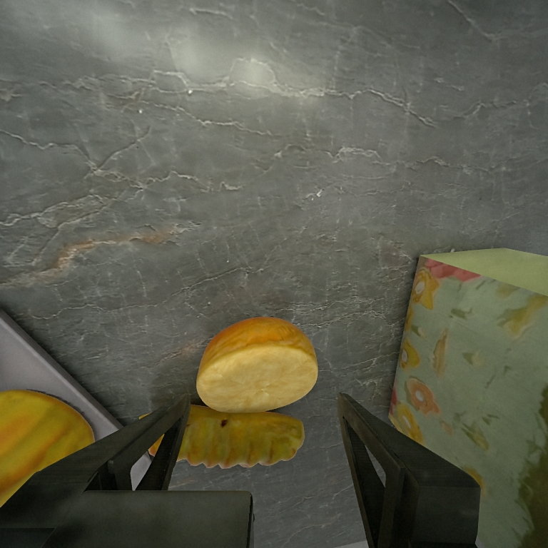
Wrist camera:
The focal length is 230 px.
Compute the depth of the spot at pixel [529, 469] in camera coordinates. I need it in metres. about 0.14 m
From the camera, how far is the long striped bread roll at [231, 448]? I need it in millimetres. about 176 mm
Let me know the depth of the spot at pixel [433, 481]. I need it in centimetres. about 7 cm
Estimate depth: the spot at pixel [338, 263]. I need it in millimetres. about 208 mm
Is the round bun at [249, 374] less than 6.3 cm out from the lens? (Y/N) N
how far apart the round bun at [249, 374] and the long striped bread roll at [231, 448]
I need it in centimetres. about 7 cm
